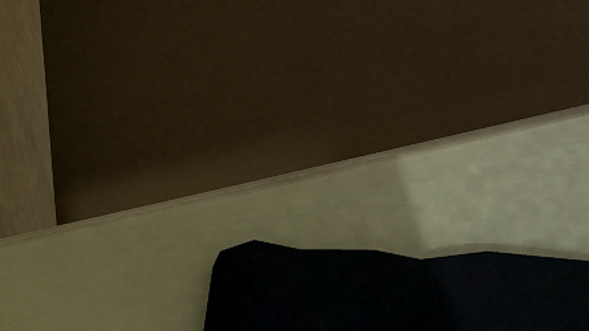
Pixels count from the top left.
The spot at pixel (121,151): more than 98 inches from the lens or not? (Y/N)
N
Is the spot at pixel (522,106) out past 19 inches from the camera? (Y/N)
Y
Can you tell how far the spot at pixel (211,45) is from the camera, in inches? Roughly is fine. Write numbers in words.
forty-eight inches
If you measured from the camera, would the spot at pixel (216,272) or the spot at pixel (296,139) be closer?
the spot at pixel (216,272)
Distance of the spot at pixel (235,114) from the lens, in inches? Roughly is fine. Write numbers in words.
forty-five inches
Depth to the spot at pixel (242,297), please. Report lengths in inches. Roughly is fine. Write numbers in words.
six inches
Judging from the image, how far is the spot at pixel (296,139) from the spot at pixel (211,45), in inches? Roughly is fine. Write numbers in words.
nine inches
